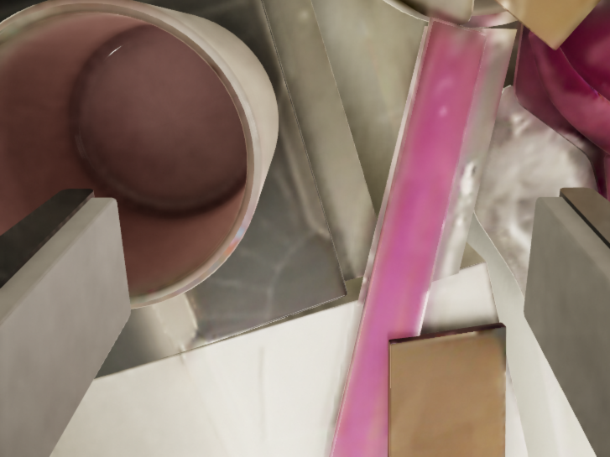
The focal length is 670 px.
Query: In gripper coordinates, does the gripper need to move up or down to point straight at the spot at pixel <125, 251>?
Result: Down.
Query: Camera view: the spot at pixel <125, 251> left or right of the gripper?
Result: Left.
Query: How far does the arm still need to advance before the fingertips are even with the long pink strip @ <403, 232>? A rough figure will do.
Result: Around 6 inches.
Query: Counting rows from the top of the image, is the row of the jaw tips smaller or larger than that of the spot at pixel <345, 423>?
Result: Smaller.
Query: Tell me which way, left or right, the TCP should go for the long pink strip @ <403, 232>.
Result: Right.
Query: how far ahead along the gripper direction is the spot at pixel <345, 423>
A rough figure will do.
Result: Around 6 inches.
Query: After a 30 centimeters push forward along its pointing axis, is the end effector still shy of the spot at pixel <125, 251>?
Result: No.
